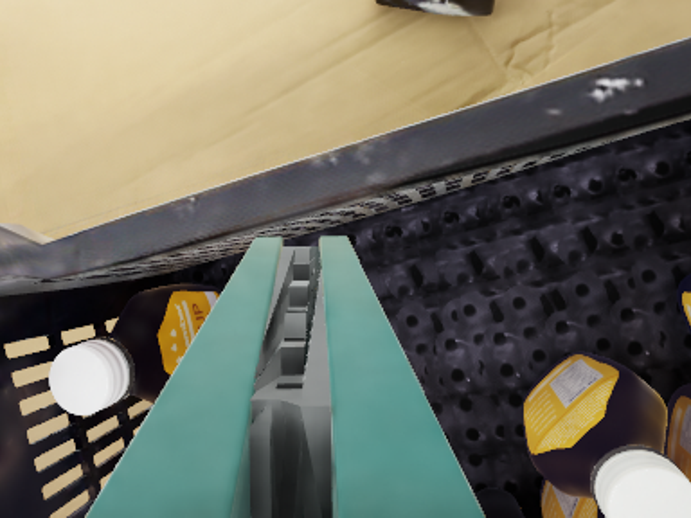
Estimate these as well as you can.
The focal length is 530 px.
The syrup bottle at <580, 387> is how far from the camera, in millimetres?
about 318mm

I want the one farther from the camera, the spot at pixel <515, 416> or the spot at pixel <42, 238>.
the spot at pixel <515, 416>

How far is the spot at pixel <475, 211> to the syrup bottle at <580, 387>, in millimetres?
about 140mm

